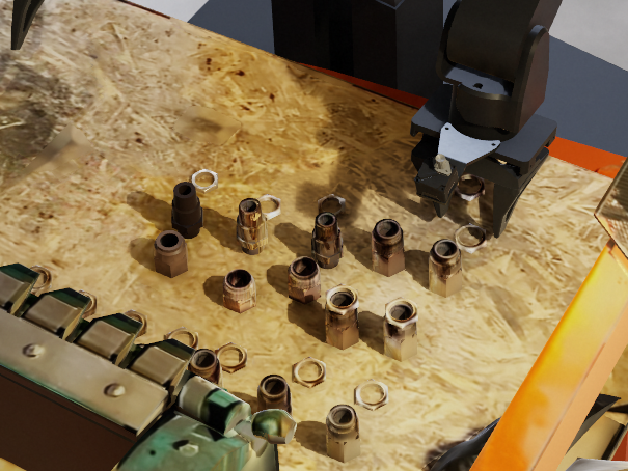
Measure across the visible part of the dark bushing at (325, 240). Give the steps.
Actual size ≈ 2.5 cm
Opposite edges: (311, 240), (342, 240)
Apparent size = 342 − 311 = 31 px
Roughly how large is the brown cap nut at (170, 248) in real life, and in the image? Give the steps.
Actual size ≈ 3.9 cm
Opposite edges: (170, 230), (170, 277)
Apparent size = 277 − 230 = 47 px
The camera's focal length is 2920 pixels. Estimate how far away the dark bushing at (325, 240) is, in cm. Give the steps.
Distance from the camera = focal length × actual size / apparent size = 2920 × 2.5 / 31 = 235.5 cm
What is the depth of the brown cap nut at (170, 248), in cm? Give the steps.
Distance from the camera = focal length × actual size / apparent size = 2920 × 3.9 / 47 = 242.3 cm
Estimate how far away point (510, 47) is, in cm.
222.0
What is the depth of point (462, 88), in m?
2.250
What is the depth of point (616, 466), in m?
1.954
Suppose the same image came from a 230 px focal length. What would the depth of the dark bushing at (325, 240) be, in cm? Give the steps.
Distance from the camera = focal length × actual size / apparent size = 230 × 2.5 / 31 = 18.5 cm
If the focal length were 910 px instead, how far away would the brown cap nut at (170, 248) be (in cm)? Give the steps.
Distance from the camera = focal length × actual size / apparent size = 910 × 3.9 / 47 = 75.5 cm
